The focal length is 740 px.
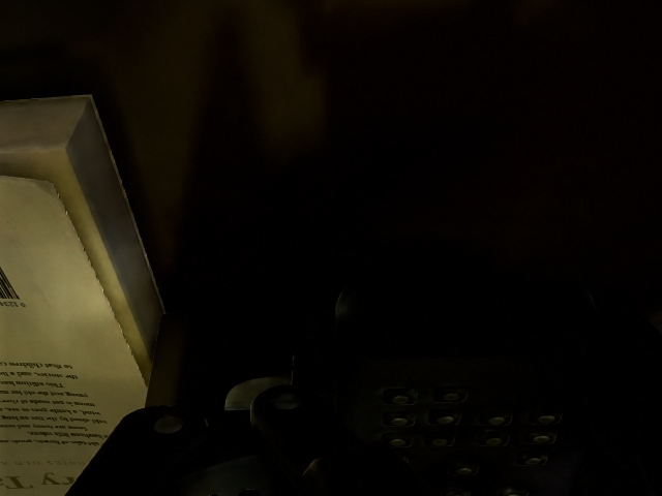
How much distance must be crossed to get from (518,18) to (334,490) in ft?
0.436

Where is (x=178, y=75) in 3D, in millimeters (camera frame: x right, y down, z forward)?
(-39, -44, 190)

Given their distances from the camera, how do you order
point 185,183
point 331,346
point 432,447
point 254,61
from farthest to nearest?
point 185,183 → point 254,61 → point 432,447 → point 331,346

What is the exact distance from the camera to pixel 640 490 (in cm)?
24.7

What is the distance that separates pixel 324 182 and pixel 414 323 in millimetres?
74

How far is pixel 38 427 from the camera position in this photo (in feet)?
0.847

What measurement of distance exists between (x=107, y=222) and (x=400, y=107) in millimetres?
86

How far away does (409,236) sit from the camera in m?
0.231

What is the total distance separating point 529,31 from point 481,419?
9.6 centimetres

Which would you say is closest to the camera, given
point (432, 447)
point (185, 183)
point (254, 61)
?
point (432, 447)

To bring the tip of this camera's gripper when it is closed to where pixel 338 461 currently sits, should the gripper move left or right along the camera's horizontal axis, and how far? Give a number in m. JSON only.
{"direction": "left", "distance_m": 0.029}

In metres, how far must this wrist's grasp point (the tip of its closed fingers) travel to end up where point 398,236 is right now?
0.066

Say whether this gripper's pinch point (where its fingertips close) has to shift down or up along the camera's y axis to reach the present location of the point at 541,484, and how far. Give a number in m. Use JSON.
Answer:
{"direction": "down", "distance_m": 0.036}

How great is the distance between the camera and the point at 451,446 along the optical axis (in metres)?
0.167

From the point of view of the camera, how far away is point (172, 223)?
22.5 cm

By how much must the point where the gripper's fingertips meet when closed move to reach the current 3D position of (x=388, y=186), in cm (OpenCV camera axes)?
(-1.3, -4.0, 4.7)

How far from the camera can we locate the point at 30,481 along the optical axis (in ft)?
0.944

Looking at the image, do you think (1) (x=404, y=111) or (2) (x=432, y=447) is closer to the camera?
(2) (x=432, y=447)

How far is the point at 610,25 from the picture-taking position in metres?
0.183

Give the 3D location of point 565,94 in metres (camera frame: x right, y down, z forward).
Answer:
(0.063, -0.041, 0.197)

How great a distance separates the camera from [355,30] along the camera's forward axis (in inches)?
7.17

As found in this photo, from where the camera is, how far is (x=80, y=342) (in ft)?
0.713

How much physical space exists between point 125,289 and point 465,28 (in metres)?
0.119

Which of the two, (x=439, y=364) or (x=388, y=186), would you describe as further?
(x=388, y=186)

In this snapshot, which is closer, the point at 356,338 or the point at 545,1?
the point at 356,338

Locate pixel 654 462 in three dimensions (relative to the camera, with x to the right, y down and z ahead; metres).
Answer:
(0.060, 0.040, 0.137)

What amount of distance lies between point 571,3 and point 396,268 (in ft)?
0.322
